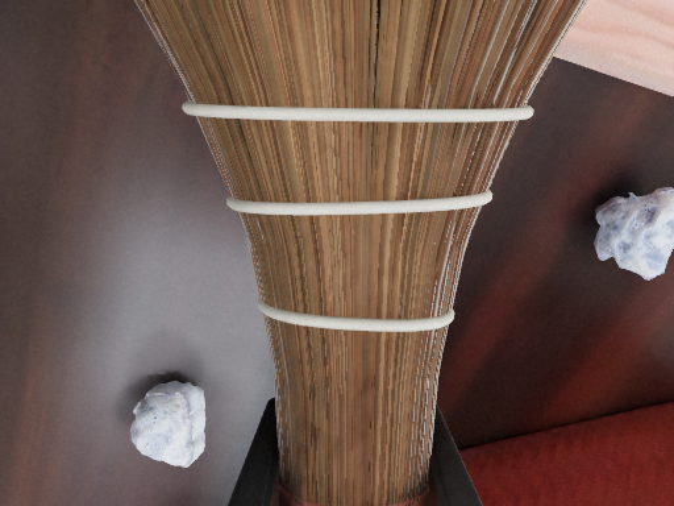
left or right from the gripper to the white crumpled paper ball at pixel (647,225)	right
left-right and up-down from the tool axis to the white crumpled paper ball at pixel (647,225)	149 millimeters right, then 52 millimeters down
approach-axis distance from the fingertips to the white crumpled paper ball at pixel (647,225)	179 millimeters
